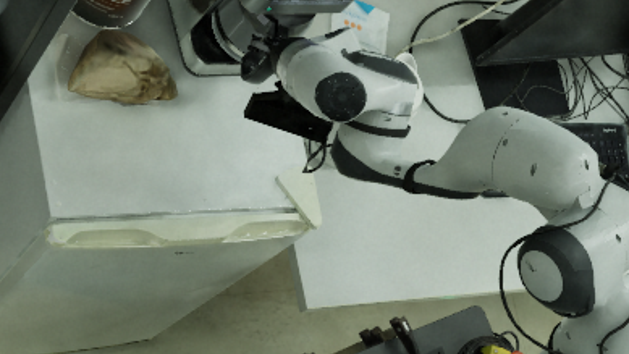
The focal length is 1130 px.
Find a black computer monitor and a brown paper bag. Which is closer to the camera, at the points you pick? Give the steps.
Black computer monitor: at (536, 33), depth ≈ 213.6 cm
Brown paper bag: at (133, 81), depth ≈ 181.7 cm
Depths: 181.7 < 213.6
Closer: brown paper bag
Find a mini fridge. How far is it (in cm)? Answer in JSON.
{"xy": [149, 286], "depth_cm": 211.9}
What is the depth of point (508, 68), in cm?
250.2
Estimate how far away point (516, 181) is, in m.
1.43
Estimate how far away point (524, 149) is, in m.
1.42
